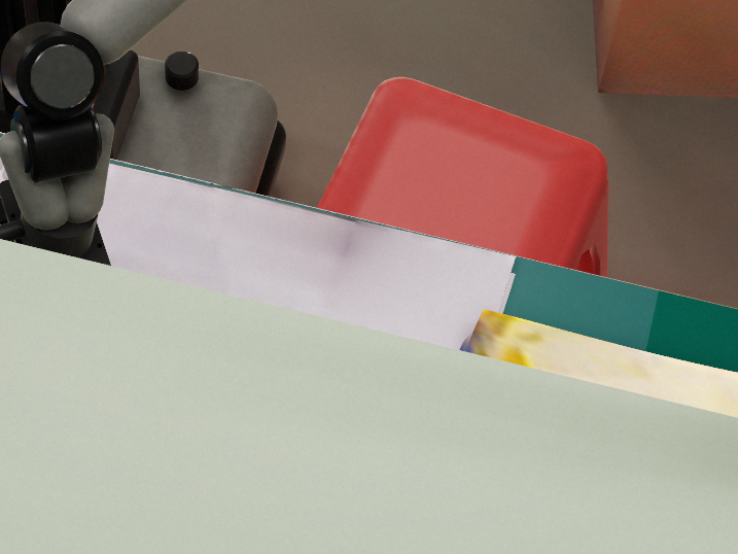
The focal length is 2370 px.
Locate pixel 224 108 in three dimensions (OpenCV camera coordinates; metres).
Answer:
(-0.171, -0.199, 2.800)

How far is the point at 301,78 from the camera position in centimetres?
307.4

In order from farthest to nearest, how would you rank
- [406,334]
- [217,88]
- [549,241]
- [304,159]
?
[304,159] > [217,88] > [549,241] > [406,334]

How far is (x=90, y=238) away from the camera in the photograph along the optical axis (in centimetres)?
179.9

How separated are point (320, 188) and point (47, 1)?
1.917 feet

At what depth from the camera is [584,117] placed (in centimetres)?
306.6

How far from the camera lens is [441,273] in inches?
81.30

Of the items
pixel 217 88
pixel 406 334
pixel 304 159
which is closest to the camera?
pixel 406 334

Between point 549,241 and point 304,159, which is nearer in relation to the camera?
point 549,241

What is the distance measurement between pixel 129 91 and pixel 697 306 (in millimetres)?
899

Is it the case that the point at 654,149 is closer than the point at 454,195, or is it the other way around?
the point at 454,195

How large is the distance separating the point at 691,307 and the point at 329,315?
0.316 meters

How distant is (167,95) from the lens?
2805 millimetres

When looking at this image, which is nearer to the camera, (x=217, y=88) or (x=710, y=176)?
(x=217, y=88)

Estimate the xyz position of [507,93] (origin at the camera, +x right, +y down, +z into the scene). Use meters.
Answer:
(0.181, -0.239, 3.080)

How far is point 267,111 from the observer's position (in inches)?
110.94

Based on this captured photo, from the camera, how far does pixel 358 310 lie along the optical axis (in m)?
2.041

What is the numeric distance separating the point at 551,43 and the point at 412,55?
186mm

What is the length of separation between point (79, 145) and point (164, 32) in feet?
4.596

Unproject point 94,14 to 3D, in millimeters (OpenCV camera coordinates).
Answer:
(-196, -186, 1683)

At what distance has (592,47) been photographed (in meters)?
3.127

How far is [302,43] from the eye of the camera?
310.4 cm

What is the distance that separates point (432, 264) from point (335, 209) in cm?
35.6
